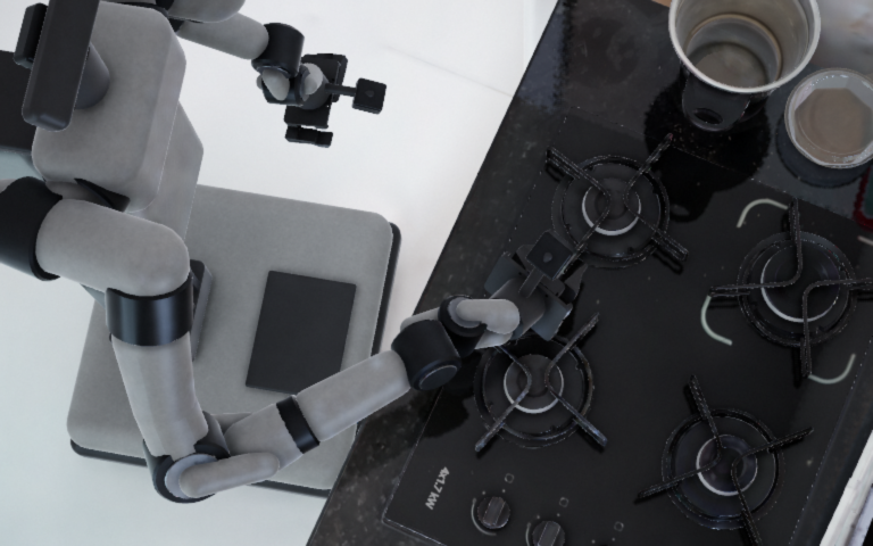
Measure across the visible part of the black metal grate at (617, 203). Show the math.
Real size: about 13.2 cm
Endpoints: (612, 157), (623, 260)
Size in pixels = sqrt((623 - 612)^2 + (260 - 157)^2) = 104 px
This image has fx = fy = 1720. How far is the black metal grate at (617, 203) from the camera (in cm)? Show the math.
Distance from the camera = focal length * real size / size in pixels = 1720 * 13.2 / 104 = 218.3 cm
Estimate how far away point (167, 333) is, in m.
1.72
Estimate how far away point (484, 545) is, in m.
2.02
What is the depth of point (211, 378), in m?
2.82
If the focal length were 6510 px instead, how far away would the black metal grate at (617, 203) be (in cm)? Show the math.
Distance from the camera = focal length * real size / size in pixels = 6510 * 13.2 / 104 = 826.3 cm
